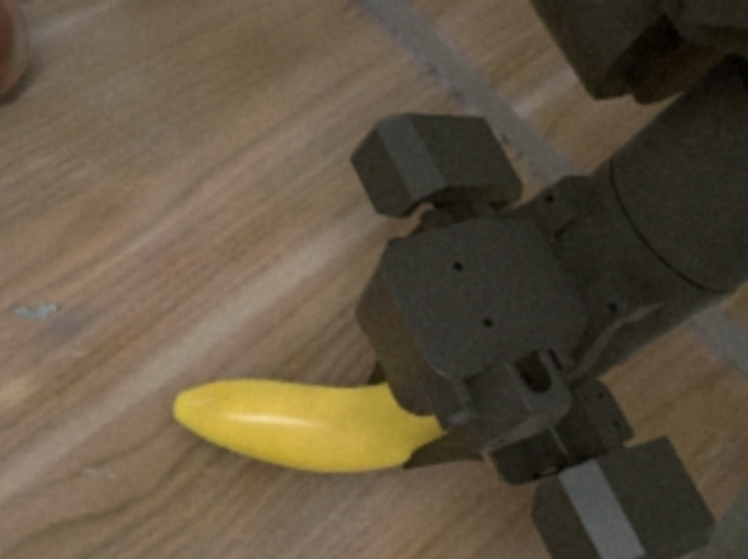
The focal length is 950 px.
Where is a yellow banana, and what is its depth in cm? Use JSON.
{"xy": [356, 422], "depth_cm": 38.3}
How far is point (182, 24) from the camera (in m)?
0.492
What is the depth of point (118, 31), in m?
0.479
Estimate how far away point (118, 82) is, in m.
0.466
